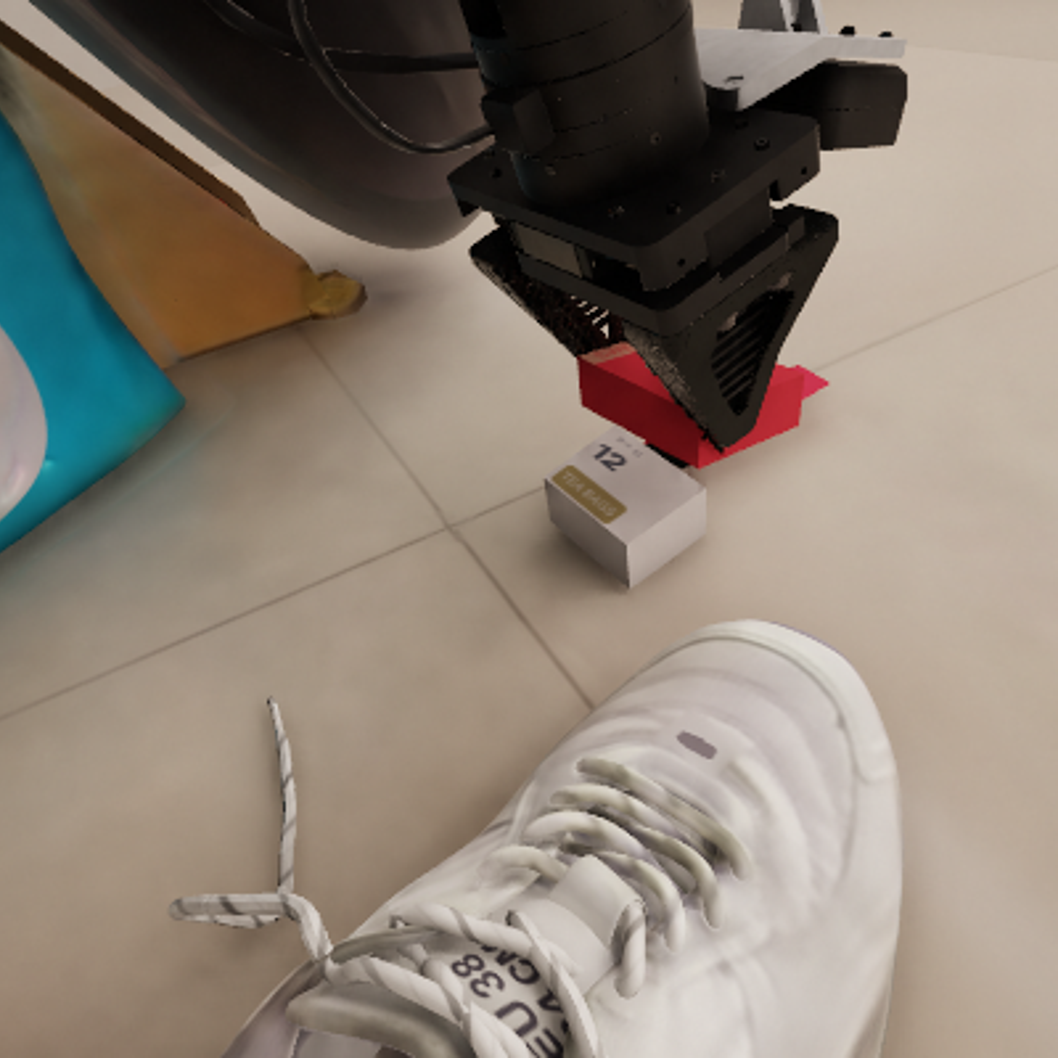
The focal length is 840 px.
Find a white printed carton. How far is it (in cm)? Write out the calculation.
Pixel: (620, 509)
Endpoints: (571, 455), (682, 552)
Size in the image = sqrt((682 - 571)^2 + (552 - 455)^2) = 147 px
Real size: about 6.2 cm
Depth = focal length * real size / size in the image = 840 * 6.2 / 147 = 35.4 cm
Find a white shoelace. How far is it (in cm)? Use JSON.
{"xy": [212, 908], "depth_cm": 18.1}
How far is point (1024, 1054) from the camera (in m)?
0.20
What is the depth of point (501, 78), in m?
0.22
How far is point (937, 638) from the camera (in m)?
0.30
